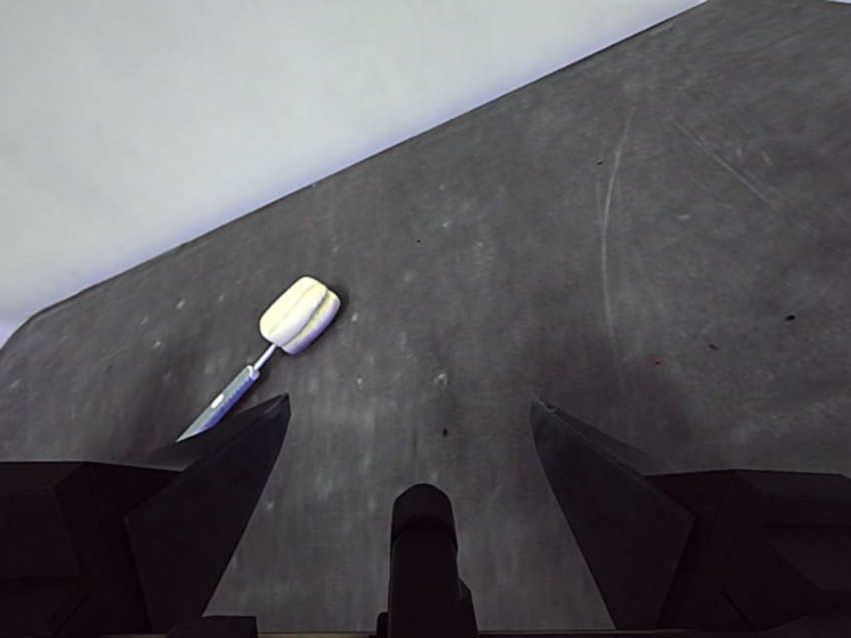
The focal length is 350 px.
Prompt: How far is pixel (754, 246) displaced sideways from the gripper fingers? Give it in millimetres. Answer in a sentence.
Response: To line the gripper up with pixel (754, 246), it needs to move 268 millimetres to the right.

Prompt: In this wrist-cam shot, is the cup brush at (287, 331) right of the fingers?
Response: nope

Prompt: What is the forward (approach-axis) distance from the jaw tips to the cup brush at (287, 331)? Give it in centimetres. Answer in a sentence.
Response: Looking down the gripper's axis, the fingertips are behind the cup brush at (287, 331) by 21 centimetres.

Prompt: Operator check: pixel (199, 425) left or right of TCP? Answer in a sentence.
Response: Pixel (199, 425) lies to the gripper's left.

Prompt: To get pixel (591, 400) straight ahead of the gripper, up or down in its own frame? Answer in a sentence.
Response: For pointing at pixel (591, 400), the required vertical shift in the gripper's frame is down.

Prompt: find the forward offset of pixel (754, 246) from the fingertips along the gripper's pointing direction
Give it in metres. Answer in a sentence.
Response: Along the gripper's pointing direction, pixel (754, 246) lies ahead of the fingertips by 0.15 metres.

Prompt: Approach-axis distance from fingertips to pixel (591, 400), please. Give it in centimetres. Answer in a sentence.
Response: The gripper's remaining advance to be level with pixel (591, 400) is 9 centimetres.

